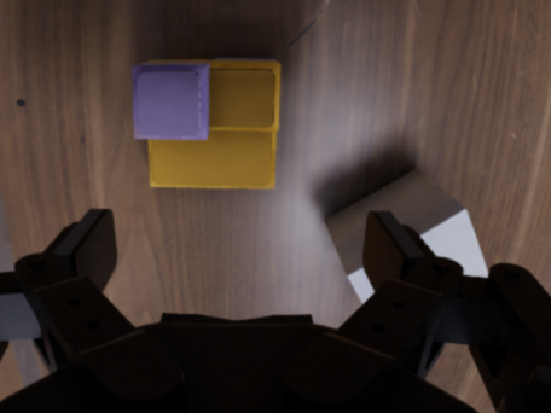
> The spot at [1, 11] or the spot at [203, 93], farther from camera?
the spot at [1, 11]
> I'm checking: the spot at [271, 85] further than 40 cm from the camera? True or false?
false
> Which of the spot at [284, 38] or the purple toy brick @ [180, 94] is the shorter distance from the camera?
the purple toy brick @ [180, 94]
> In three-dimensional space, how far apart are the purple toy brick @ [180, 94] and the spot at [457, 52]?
around 16.4 cm
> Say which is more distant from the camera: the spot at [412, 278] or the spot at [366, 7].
the spot at [366, 7]
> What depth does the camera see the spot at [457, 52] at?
around 23.8 cm
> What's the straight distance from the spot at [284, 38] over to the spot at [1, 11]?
around 16.5 cm
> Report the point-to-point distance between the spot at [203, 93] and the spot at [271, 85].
around 3.3 cm
